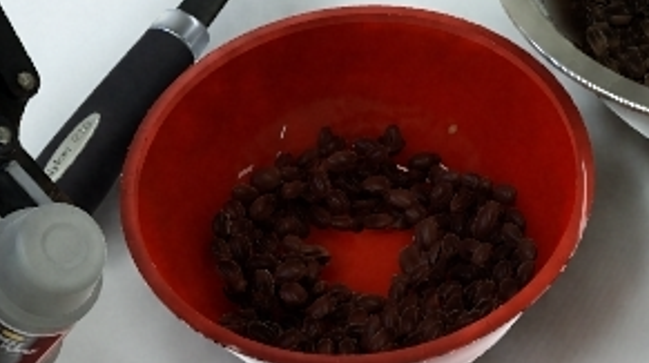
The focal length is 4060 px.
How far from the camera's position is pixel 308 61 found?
144.2 centimetres

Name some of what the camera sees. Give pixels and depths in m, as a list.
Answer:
- red bowl [284,76]: 1.443 m
- grey container [27,292]: 1.197 m

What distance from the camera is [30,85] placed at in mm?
1240

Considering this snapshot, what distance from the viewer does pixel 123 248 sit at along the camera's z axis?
1450 millimetres

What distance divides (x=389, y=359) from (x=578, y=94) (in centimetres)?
18.4

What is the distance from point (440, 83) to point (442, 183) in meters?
0.037

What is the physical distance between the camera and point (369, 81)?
144.7cm

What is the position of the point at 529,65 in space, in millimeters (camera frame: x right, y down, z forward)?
(71, -40, 1410)

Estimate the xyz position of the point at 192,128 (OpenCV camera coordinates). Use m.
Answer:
(-0.046, -0.019, 1.428)

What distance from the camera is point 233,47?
142.9cm

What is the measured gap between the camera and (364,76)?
1447mm

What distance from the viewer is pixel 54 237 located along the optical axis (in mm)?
1198

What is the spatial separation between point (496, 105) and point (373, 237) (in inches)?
2.50

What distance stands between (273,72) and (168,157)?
0.052 metres

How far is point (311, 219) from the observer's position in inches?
56.68
